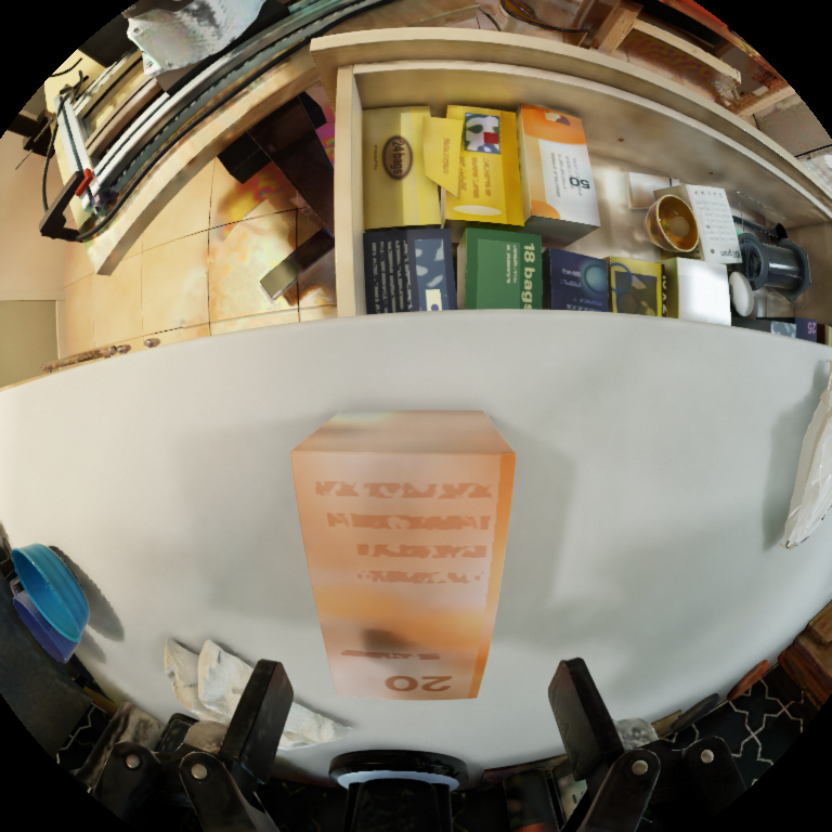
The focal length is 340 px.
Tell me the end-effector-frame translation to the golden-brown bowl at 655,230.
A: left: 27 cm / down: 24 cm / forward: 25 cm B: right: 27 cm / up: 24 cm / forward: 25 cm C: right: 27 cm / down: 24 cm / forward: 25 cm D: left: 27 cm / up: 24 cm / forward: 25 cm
B
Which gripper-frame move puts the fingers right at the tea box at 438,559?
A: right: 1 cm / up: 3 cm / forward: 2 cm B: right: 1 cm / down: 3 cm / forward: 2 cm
A
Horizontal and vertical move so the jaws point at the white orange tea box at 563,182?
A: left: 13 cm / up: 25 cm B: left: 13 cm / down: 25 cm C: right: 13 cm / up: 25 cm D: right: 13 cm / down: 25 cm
C
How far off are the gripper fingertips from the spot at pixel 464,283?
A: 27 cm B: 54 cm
A
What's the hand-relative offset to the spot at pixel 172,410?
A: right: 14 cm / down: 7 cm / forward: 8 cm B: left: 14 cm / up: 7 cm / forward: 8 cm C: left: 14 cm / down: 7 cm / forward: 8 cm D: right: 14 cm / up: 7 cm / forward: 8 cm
B
